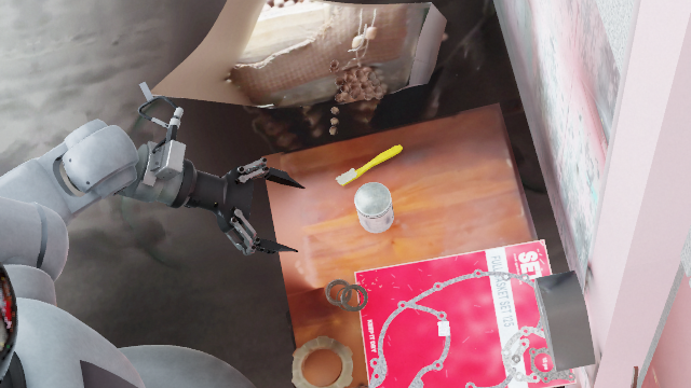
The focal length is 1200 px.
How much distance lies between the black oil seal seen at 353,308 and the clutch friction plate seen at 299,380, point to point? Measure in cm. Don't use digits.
fourteen centimetres

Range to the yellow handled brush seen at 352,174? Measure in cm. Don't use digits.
one hundred ninety-three centimetres

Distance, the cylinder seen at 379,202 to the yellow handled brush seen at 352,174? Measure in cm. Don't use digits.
eleven centimetres

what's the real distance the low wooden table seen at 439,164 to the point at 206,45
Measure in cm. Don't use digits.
forty-two centimetres

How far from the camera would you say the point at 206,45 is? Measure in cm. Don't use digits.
one hundred ninety-one centimetres

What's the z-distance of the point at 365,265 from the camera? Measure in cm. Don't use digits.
one hundred eighty-seven centimetres

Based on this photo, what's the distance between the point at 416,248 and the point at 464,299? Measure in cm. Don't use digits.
eleven centimetres

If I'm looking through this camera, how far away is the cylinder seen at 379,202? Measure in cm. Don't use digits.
one hundred eighty-four centimetres

